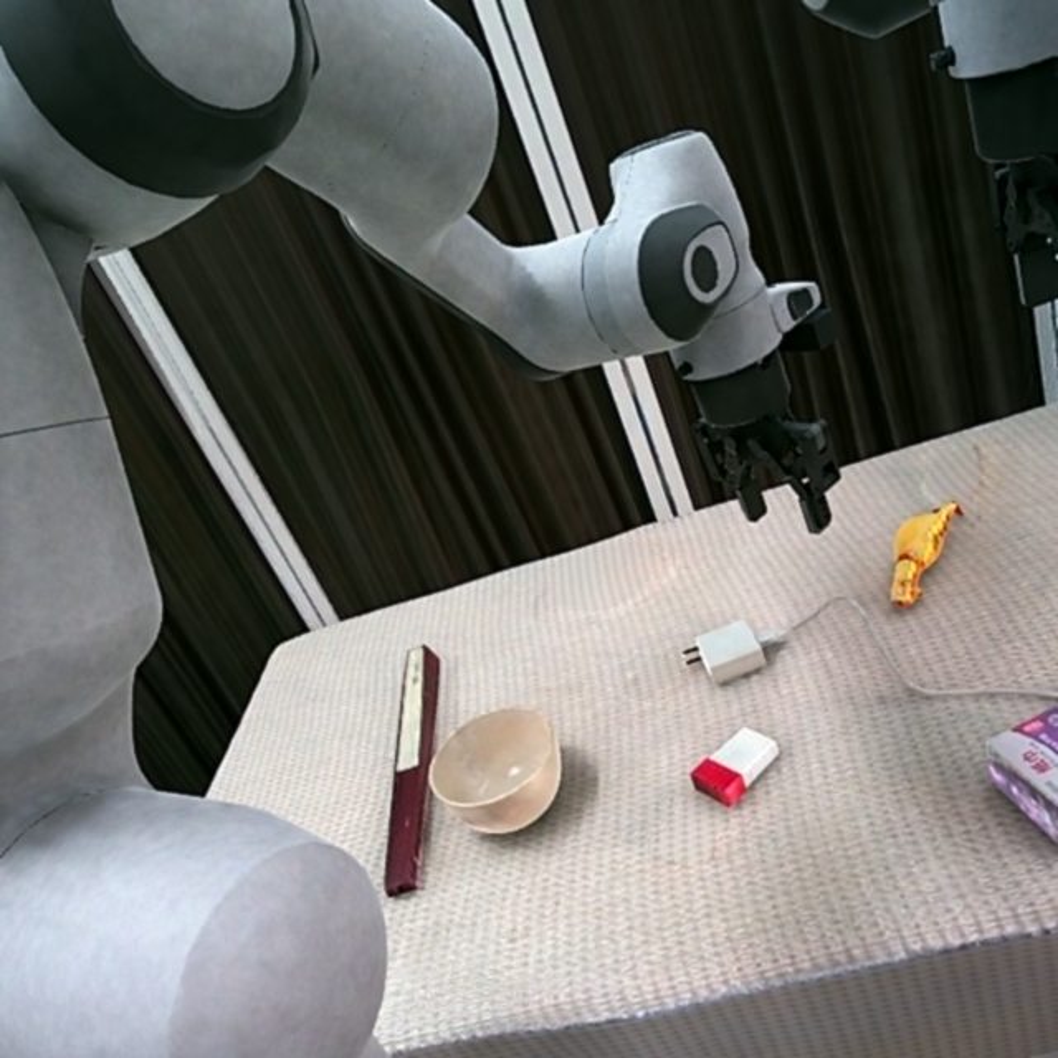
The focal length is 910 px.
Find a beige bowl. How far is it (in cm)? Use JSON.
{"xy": [488, 752], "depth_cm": 84.9}
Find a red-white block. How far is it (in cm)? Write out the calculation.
Location: (746, 756)
Endpoints: (732, 738), (763, 770)
Span in pixels = sqrt((763 - 732)^2 + (770 - 738)^2) = 45 px
True span ≈ 3.6 cm
Distance = focal length * true span / span in pixels = 910 * 3.6 / 45 = 72.8 cm
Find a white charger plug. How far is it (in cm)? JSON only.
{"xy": [731, 643], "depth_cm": 85.1}
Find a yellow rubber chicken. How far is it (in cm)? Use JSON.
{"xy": [923, 533], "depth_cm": 87.0}
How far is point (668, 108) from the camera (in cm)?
114.0
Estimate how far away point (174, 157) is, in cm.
29.8
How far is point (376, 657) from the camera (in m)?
1.122
